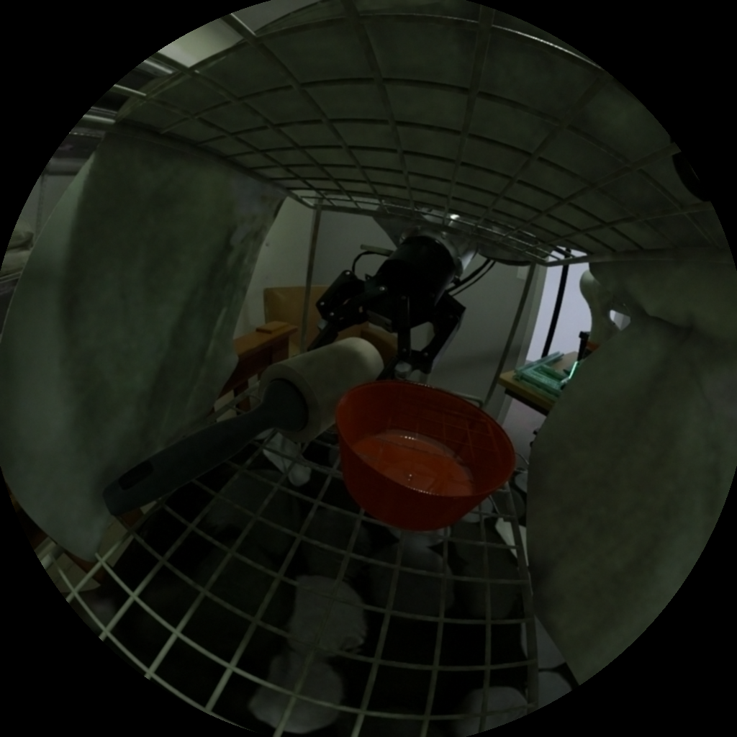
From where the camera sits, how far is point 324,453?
415 mm

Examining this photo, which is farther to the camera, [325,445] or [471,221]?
[471,221]

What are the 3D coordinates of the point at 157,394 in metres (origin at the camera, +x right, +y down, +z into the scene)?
(-0.128, 0.016, 0.123)

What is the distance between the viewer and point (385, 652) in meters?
0.139

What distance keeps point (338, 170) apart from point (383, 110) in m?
0.083

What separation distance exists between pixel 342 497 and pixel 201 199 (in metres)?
0.353

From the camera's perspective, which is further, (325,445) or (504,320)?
(504,320)

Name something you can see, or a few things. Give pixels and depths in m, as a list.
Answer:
- white wire rack (527, 601): 0.087 m
- red bowl (365, 408): 0.199 m

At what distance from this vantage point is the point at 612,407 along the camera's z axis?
0.371 ft

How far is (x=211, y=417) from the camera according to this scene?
184 millimetres

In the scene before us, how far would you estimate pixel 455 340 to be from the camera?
1780 millimetres

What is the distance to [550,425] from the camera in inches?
5.38

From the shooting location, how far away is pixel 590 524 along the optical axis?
0.092m

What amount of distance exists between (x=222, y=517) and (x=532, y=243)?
44.8 cm

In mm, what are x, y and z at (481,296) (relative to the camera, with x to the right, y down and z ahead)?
(771, -492, 1628)

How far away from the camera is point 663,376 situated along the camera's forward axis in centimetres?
8.8

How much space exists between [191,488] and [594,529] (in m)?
0.403

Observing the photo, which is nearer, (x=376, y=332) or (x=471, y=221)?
(x=471, y=221)
